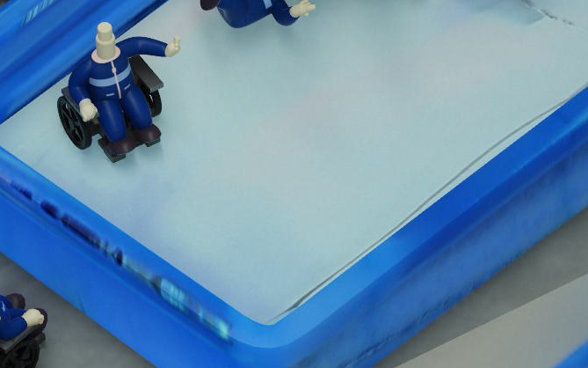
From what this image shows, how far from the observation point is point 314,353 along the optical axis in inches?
58.16

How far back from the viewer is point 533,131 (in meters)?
1.52

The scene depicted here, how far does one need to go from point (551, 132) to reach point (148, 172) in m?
0.19

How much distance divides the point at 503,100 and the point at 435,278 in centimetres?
12.6

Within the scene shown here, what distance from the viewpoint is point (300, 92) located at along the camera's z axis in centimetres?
161.5

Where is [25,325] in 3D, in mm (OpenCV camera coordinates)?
(-113, 59, 1484)

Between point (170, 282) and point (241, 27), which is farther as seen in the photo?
point (241, 27)

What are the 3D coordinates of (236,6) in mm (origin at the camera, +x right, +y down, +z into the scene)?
(-26, -80, 1601)

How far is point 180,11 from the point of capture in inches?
65.04

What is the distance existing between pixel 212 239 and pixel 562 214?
15.5cm

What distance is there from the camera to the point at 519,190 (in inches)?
59.67

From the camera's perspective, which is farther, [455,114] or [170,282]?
[455,114]

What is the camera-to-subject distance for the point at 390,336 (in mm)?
1509

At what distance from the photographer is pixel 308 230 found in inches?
61.29

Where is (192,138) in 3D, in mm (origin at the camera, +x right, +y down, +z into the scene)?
(-46, -20, 1596)

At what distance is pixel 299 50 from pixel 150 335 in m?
0.19

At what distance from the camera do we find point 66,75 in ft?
5.35

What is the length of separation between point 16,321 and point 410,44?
10.16 inches

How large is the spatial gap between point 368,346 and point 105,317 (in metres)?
0.12

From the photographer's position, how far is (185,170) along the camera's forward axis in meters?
1.58

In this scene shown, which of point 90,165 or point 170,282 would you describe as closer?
point 170,282
